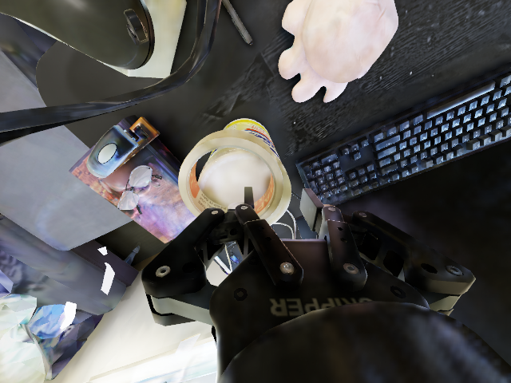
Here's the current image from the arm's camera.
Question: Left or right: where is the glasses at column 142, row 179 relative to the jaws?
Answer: left

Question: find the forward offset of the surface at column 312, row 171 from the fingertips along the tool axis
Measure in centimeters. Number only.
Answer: 22.3

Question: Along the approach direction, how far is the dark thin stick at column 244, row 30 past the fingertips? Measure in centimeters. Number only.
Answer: 21.4

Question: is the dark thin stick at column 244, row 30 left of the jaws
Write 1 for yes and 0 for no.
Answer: 1

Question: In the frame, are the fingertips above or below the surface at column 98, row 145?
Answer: below

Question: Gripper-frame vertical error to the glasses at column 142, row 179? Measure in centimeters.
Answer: 4.9 down

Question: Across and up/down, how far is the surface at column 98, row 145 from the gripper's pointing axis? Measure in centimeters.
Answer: 22.7 left / 2.8 up

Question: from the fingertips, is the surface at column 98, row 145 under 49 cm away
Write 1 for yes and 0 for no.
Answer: 1

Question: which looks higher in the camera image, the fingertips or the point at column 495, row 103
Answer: the point at column 495, row 103

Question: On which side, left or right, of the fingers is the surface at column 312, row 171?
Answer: right

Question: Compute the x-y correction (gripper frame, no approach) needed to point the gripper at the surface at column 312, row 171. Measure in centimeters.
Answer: 11.5 right / 5.3 down

